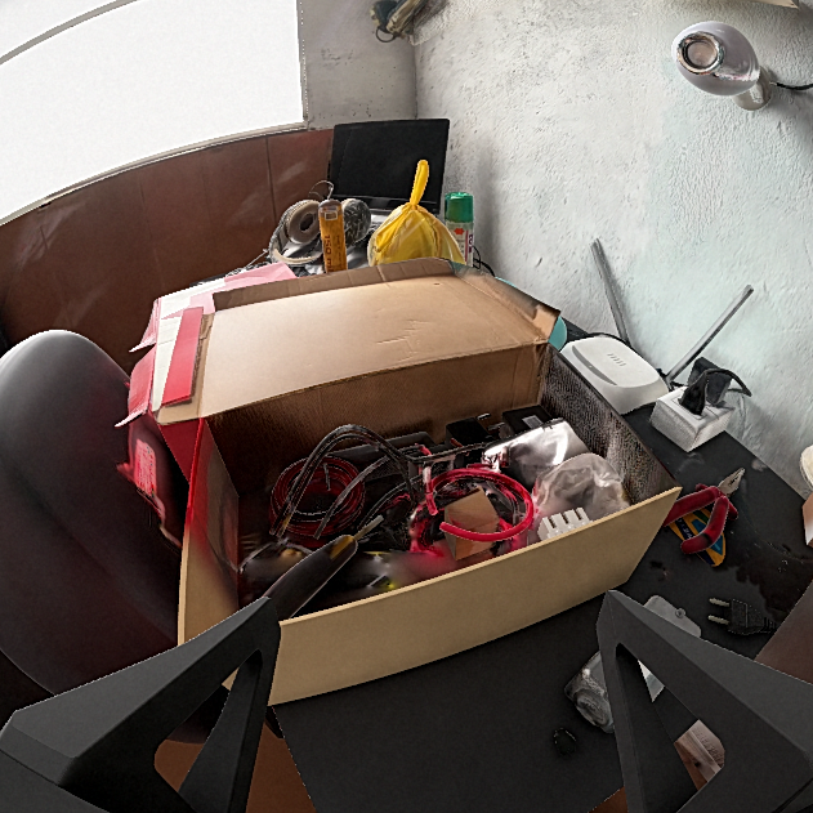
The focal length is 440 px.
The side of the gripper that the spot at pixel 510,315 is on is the right.
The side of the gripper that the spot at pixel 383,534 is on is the left.
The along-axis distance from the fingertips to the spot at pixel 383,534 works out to 23 centimeters.
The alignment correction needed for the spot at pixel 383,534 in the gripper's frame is 5 centimeters left and 13 centimeters down.
